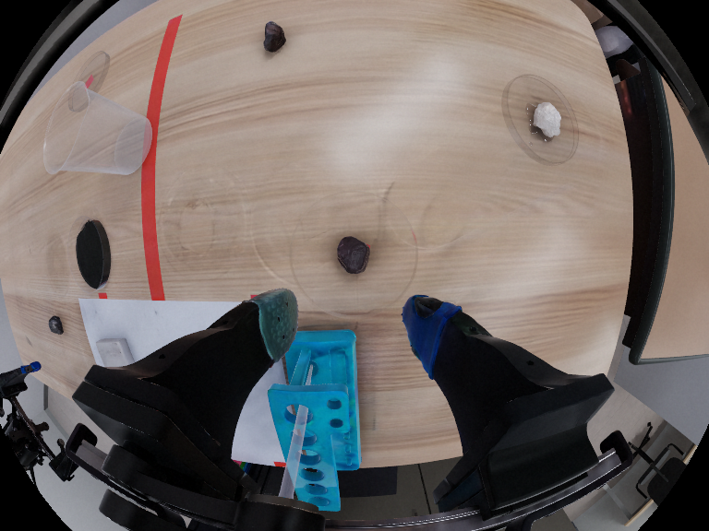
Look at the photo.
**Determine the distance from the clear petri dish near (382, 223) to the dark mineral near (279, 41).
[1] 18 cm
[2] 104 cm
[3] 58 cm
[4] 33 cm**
[1]

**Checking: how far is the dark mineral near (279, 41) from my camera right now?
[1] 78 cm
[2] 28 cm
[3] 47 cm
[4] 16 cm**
[4]

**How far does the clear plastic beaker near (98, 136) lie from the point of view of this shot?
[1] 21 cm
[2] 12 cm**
[2]

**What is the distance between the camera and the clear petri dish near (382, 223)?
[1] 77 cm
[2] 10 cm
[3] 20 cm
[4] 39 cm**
[3]

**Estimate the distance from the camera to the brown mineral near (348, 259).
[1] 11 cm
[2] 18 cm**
[2]

